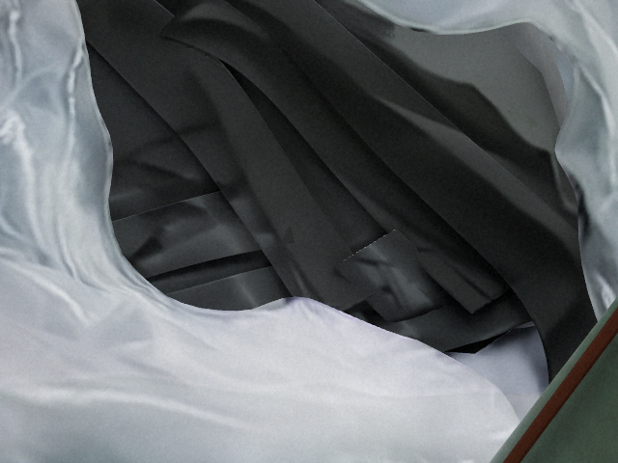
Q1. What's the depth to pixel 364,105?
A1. 22 in.

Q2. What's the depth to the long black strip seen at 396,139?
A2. 21 in.

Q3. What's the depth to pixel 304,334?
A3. 19 in.

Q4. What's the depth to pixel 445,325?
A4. 21 in.

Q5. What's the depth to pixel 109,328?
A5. 17 in.

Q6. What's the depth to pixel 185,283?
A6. 21 in.

